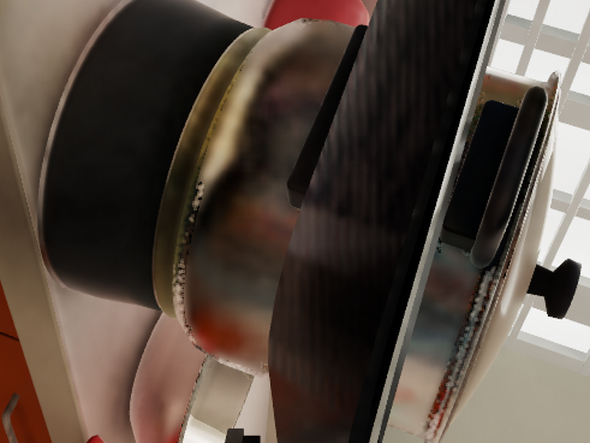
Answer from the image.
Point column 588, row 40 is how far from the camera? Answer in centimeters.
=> ~116.8cm
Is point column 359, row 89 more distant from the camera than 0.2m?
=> nope
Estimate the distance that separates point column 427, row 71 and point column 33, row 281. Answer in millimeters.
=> ~591mm
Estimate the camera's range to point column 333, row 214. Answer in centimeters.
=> ~11.3cm
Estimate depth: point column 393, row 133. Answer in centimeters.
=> ~11.6cm
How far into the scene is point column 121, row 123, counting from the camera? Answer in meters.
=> ~0.587m
